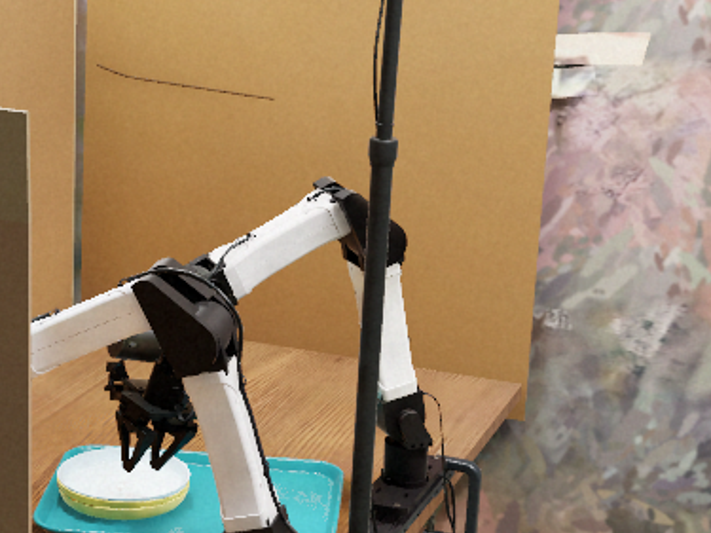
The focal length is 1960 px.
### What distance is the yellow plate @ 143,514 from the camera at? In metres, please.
2.66m

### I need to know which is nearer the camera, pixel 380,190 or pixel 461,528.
pixel 380,190

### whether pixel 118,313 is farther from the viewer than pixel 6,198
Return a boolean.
true

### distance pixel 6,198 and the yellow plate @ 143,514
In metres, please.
1.11m

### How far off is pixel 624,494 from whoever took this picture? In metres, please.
3.29m

